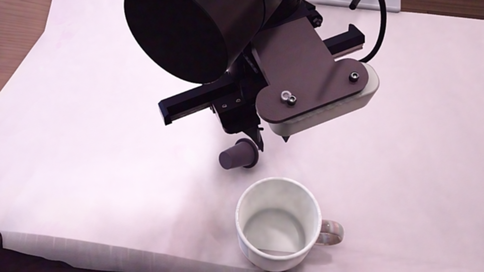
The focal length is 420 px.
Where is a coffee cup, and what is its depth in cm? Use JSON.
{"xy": [268, 226], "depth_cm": 48.3}
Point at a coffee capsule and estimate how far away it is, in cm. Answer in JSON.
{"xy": [244, 157], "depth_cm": 49.2}
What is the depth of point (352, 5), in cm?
20.6
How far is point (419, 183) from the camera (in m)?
0.509
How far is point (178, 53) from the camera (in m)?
0.219
